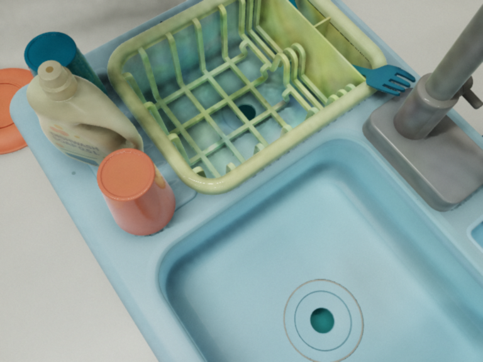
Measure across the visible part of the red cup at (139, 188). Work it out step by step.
True span ≈ 3.5 cm
Edges: (107, 205), (164, 177)
Span in the image = √((164 − 107)² + (205 − 177)²) = 64 px
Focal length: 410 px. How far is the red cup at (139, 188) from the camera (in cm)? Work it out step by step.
Distance = focal length × true span ÷ span in the image = 410 × 3.5 ÷ 64 = 22.4 cm
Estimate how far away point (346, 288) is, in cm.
31.5
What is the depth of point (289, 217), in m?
0.333
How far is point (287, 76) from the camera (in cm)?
34.5
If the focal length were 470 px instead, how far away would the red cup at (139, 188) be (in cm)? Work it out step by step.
Distance = focal length × true span ÷ span in the image = 470 × 3.5 ÷ 64 = 25.7 cm
